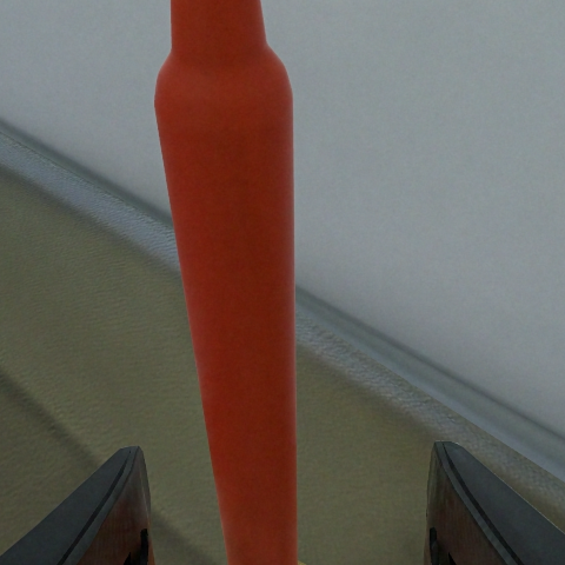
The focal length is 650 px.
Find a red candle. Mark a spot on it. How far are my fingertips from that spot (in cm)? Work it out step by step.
Where the fingertips would meet: at (283, 481), depth: about 10.0 cm
Red candle: at (213, 108), depth: about 4.9 cm
Ahead = object depth - fingertip depth = 4.9 - 10.0 = -5.1 cm
Right of the fingertips: about -0.7 cm
Down from the fingertips: about -4.3 cm
Total distance = sqrt(ahead^2 + right^2 + down^2) = sqrt((-5.1)^2 + (-0.7)^2 + (-4.3)^2) = 6.7 cm
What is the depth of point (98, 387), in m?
0.283
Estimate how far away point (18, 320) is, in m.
0.315
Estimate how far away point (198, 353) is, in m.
0.071
